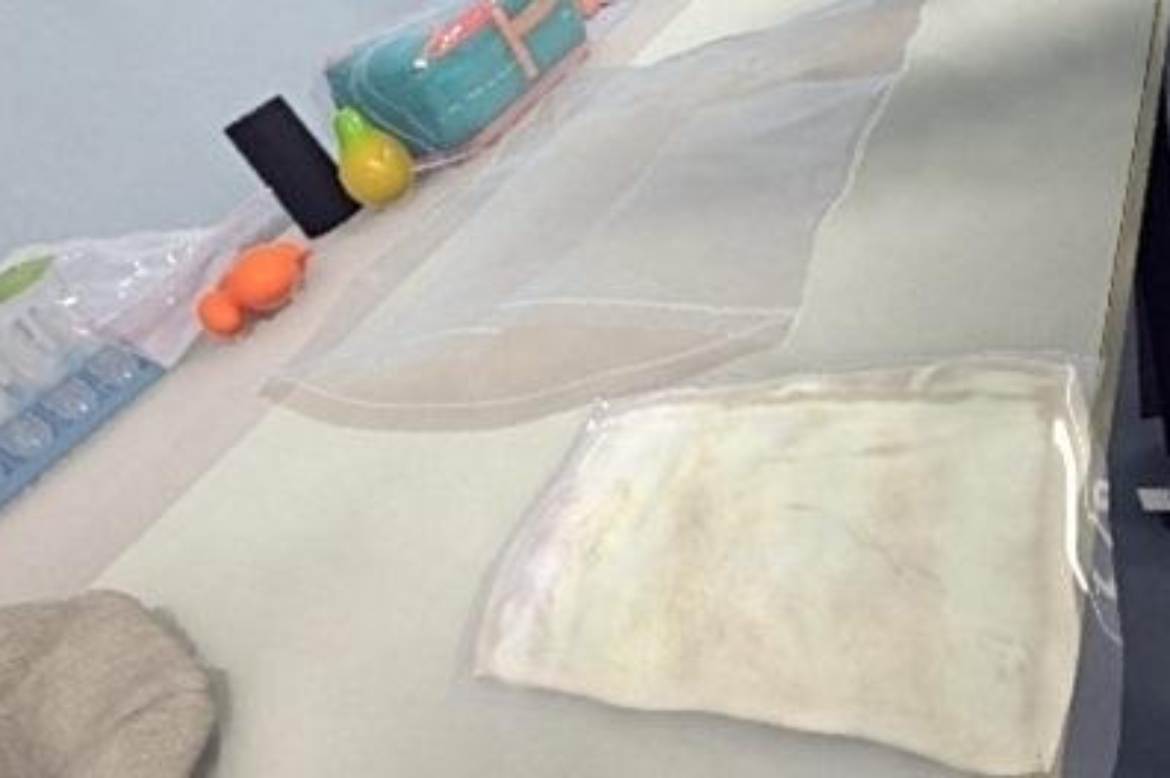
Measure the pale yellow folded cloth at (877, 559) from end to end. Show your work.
Physical span ~ 14.1 cm
Endpoints: (530, 504), (1116, 598)
Apparent span = sqrt((1116 - 530)**2 + (598 - 504)**2) = 593 px
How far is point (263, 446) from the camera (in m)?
0.378
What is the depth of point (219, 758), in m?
0.213
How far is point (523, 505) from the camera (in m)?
0.238
